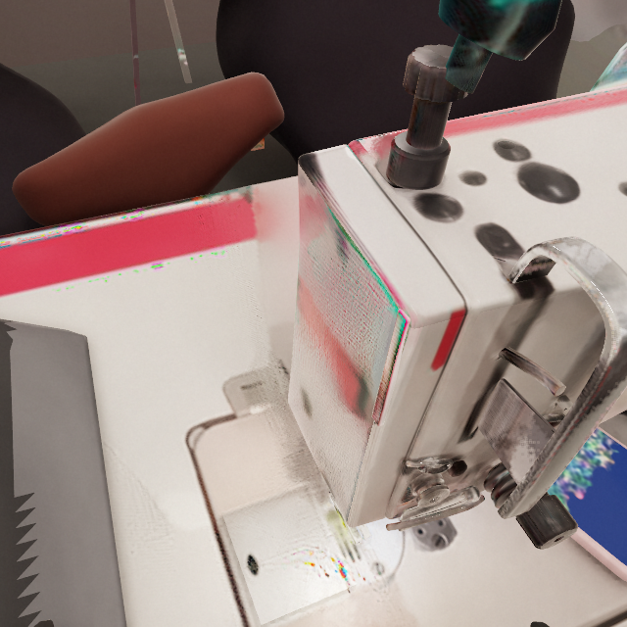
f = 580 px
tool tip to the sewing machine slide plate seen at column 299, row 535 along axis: 172 mm
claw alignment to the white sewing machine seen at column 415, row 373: 34 mm to the right and 45 mm up
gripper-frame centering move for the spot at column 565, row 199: 78 mm to the right and 90 mm up
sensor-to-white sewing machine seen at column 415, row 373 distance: 152 mm
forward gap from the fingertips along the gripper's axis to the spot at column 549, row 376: 15 mm
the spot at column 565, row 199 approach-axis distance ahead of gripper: 43 mm
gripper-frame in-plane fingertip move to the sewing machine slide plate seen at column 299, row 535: 11 mm to the right and 90 mm down
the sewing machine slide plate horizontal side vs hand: Right
